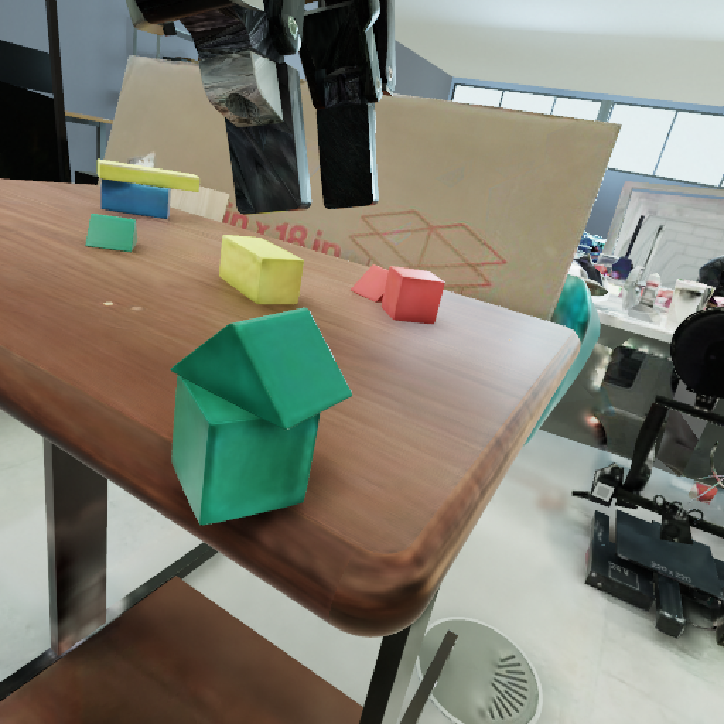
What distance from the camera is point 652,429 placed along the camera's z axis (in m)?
1.217

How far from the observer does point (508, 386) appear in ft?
0.854

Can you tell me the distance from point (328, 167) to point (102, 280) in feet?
0.542

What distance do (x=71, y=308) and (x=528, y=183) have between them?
0.369 metres

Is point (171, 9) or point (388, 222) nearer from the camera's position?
point (171, 9)

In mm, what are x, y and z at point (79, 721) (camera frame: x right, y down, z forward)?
(-394, 502, 715)

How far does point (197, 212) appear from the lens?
605 millimetres

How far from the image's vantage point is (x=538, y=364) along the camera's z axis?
30.5 centimetres

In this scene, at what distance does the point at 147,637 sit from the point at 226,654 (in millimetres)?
135

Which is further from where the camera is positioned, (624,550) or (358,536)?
(624,550)

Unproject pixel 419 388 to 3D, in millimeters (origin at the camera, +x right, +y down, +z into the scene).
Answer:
(26, 12, 236)

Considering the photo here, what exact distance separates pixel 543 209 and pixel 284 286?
0.252m

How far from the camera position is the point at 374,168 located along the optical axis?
0.661ft

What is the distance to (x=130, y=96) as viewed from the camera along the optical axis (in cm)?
65.5

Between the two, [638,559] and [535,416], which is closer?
[535,416]

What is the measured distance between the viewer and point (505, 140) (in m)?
0.452

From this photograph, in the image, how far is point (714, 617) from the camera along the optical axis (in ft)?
3.943
